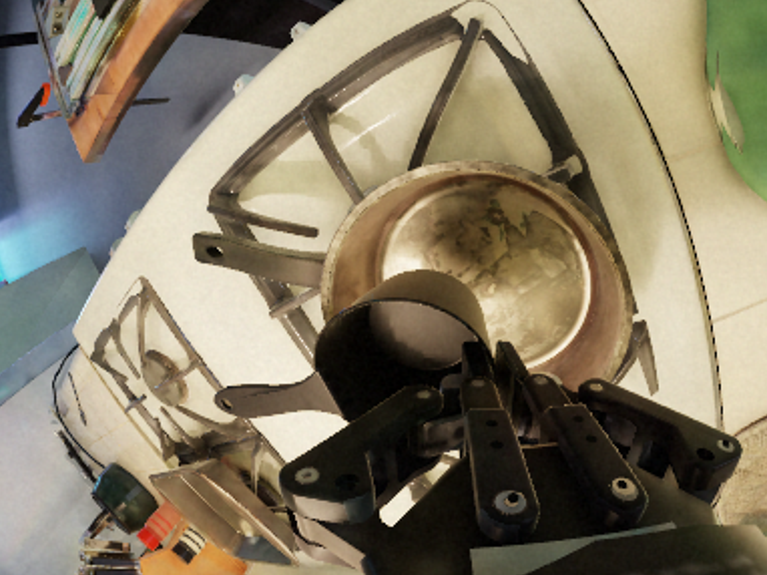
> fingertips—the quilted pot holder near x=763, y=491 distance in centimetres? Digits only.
34.7
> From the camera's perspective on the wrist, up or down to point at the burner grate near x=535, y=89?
up
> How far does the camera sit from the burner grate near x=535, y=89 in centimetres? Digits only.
18.6
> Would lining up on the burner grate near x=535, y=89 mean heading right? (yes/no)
yes
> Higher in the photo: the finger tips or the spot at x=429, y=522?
the finger tips
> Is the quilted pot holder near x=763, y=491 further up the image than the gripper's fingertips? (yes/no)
no
